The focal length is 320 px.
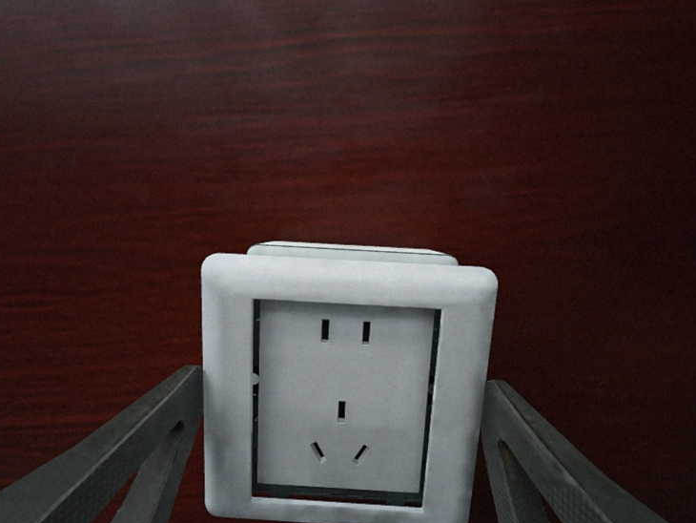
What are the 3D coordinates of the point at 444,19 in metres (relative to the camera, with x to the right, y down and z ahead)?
(0.047, -0.118, 0.154)

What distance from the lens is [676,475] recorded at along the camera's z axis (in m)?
0.185

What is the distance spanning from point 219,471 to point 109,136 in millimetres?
168

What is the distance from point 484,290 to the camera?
0.293ft

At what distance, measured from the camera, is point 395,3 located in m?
0.154

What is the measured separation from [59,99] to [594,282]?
29.5cm

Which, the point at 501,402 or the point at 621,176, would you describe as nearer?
the point at 501,402

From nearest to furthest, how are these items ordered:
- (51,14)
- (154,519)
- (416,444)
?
1. (154,519)
2. (416,444)
3. (51,14)

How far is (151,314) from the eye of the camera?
0.174 metres

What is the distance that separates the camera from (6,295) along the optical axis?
173mm

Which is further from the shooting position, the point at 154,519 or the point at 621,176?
the point at 621,176

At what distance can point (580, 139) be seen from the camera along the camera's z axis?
16.2cm

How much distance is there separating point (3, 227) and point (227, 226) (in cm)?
12.2

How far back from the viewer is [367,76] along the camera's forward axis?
0.518 feet

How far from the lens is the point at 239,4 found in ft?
0.504

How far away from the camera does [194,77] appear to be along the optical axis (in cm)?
15.8

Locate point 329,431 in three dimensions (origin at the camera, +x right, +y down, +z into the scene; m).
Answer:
(-0.006, 0.055, 0.103)

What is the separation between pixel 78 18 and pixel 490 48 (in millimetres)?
205

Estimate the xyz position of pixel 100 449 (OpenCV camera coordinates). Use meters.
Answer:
(-0.049, 0.037, 0.062)

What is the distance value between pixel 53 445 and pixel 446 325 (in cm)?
24.0

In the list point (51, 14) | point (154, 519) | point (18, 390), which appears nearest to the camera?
point (154, 519)

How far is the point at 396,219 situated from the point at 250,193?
0.078 metres

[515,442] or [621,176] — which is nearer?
[515,442]
